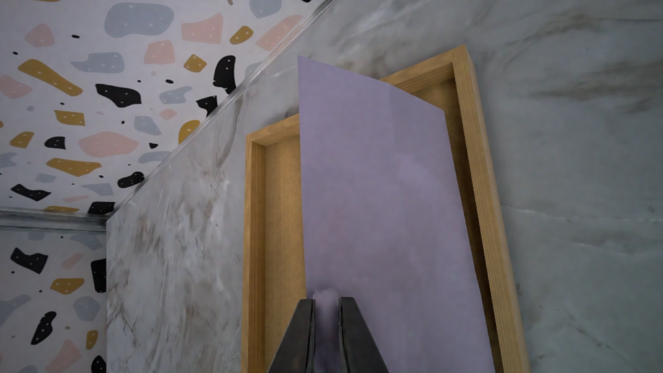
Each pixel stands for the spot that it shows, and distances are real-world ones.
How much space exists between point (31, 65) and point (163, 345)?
1.016ft

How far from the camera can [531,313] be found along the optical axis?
15.9cm

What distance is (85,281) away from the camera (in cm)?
49.9

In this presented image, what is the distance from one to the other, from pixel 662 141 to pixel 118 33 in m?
0.401

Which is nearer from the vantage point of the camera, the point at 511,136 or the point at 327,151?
the point at 327,151

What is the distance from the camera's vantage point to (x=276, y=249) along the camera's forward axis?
10.22 inches

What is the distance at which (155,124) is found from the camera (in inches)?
15.81

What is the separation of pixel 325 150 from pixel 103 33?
29.4 centimetres

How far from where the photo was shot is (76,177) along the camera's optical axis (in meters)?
0.439

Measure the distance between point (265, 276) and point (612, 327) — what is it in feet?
0.717

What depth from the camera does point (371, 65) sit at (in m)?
0.246

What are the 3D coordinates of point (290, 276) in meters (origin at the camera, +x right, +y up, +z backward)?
(-0.032, -0.071, -0.246)

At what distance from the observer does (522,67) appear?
18.2 centimetres

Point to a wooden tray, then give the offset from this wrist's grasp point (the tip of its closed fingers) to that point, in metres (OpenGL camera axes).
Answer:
[254,335], offset (-0.059, -0.075, -0.143)

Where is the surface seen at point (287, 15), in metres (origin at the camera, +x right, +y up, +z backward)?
(-0.046, 0.181, -0.329)

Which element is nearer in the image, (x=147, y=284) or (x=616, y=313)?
(x=616, y=313)

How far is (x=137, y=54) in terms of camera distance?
0.315 m

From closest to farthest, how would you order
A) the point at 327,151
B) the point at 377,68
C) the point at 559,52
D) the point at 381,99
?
the point at 327,151 < the point at 381,99 < the point at 559,52 < the point at 377,68
